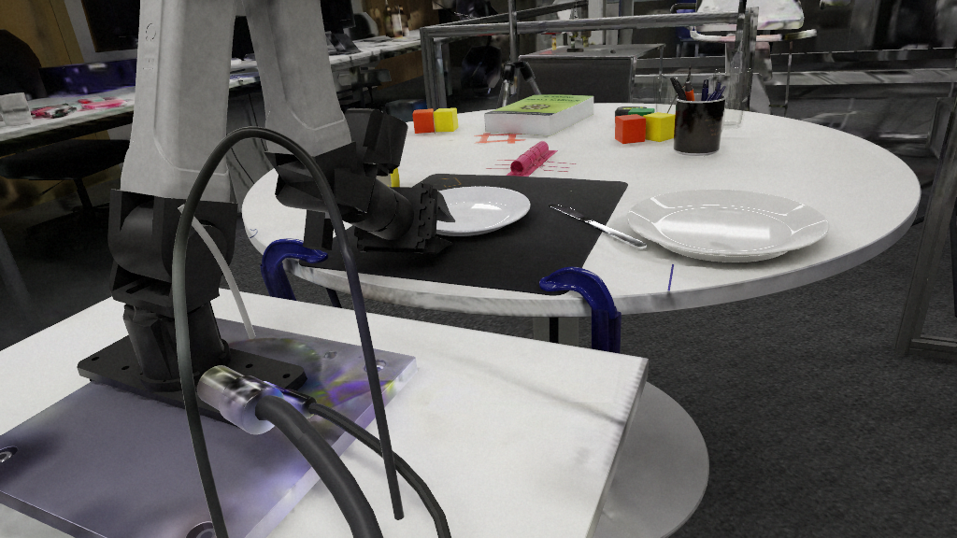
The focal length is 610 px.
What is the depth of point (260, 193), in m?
1.13
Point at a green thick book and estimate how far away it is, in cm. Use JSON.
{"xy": [526, 111], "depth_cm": 143.5}
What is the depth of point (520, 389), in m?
0.48
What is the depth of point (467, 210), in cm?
93.3
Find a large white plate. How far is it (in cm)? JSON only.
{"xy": [750, 220], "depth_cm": 80.8}
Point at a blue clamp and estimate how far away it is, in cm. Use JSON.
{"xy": [588, 290], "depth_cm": 66.1}
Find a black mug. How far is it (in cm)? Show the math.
Position in the image: (704, 124)
Edges: (674, 123), (724, 126)
Span in pixels = sqrt((724 - 674)^2 + (126 - 123)^2) = 50 px
Actual span ≈ 9.1 cm
Depth = focal length * actual span / span in pixels = 610 * 9.1 / 50 = 111.0 cm
